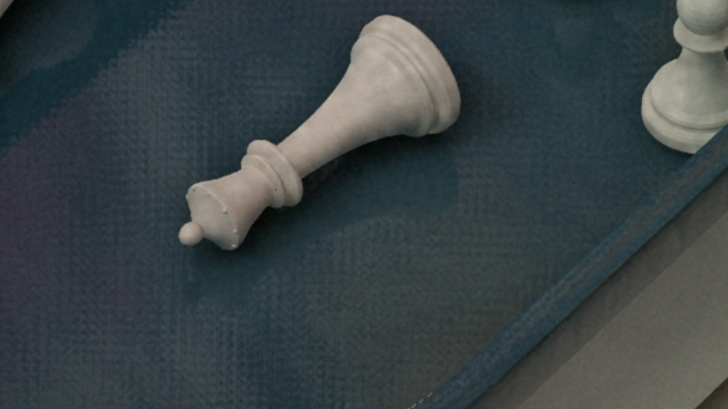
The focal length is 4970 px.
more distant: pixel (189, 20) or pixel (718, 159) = pixel (189, 20)
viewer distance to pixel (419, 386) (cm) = 66.2
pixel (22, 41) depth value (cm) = 70.8
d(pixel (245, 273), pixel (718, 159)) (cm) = 9.6
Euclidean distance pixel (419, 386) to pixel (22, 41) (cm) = 8.7
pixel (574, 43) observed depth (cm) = 70.8
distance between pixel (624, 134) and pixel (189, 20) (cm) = 6.5
